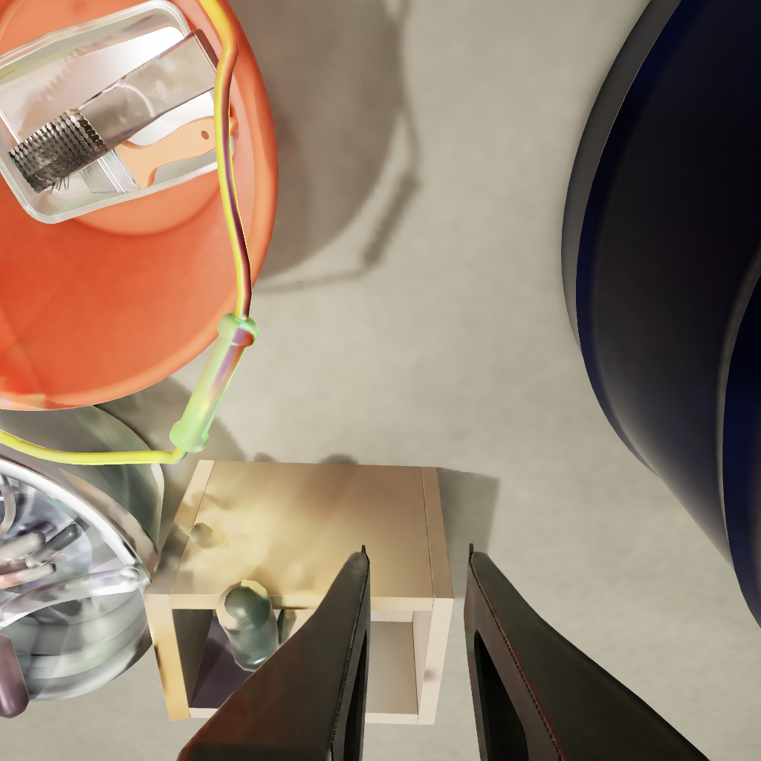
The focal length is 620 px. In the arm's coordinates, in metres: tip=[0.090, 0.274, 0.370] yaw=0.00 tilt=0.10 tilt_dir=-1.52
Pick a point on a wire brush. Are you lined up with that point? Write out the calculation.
Wire brush: at (148, 95)
Where the gripper would land: (388, 174)
Gap right in the image ≈ -0.162 m
Gap up in the image ≈ 0.068 m
Image right, in the arm's axes = (cos(yaw), sin(yaw)) = (cos(0.00), sin(0.00)) = (1.000, 0.000)
Image up, in the arm's axes = (-sin(yaw), cos(yaw)) = (0.000, 1.000)
Move = gap right × image right + gap up × image up = -0.162 × (1.000, 0.000) + 0.068 × (0.000, 1.000) = (-0.162, 0.068) m
Target = tip + move = (0.090, 0.274) + (-0.162, 0.068) = (-0.072, 0.342) m
Length of the move = √((-0.162)² + 0.068²) = 0.176 m
Lined up (within 0.02 m)? 0.176 ≥ 0.02, so no
